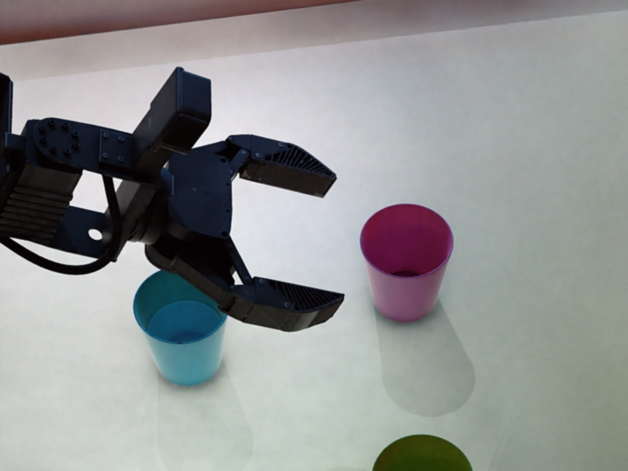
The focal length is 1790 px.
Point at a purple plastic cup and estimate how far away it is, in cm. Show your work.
Position in the image: (410, 286)
Opposite edges: (383, 315), (418, 204)
Span in the image = sqrt((418 - 383)^2 + (315 - 204)^2) = 116 px
Actual span: about 9.8 cm
Distance from the camera = focal length * actual span / span in the image = 1790 * 9.8 / 116 = 151.2 cm
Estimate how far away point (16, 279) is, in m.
1.53
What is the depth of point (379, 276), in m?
1.44
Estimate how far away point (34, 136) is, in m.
1.21
